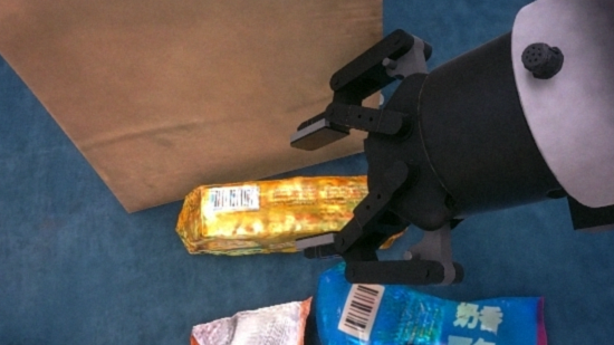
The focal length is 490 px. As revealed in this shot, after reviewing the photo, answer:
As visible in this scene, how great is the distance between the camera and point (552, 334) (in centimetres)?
36.0

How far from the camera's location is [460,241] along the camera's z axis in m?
0.40

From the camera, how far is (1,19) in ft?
0.77

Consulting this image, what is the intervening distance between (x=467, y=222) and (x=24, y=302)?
0.37 meters

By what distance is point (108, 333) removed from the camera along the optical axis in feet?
1.23

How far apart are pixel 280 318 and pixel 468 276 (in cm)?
15.2

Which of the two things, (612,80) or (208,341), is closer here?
(612,80)

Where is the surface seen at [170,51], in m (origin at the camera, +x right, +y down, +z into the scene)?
(-0.078, -0.069, 0.277)

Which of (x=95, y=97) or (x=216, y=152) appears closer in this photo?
(x=95, y=97)

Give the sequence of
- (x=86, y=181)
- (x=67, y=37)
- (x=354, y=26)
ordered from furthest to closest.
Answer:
(x=86, y=181)
(x=354, y=26)
(x=67, y=37)

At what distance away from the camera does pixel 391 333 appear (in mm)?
318

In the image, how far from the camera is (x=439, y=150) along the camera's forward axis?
20.8 cm

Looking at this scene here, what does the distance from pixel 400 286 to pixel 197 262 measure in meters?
0.17

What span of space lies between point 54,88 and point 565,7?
26.3cm

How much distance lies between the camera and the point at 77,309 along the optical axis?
0.39 m

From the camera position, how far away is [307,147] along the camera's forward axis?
33.4 cm

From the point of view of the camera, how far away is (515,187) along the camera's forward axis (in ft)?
0.65

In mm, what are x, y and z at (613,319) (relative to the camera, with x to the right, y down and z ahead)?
(228, 109, 363)

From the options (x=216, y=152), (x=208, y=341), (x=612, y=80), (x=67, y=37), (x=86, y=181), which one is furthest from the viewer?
(x=86, y=181)

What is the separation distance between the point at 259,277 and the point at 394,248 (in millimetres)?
112

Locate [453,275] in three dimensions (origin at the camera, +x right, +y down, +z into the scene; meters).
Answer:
(0.071, 0.050, 0.236)

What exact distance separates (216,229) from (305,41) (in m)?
0.15

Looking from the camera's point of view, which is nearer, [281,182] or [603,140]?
[603,140]
